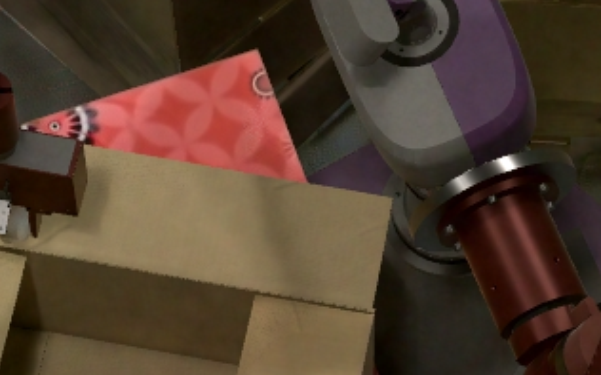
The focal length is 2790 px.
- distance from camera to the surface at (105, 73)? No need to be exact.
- The surface at (105, 73) sits about 399 centimeters away.
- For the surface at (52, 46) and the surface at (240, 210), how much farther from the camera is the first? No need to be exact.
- 117 centimeters behind.
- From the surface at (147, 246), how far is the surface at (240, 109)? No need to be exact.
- Looks like 39 centimeters.
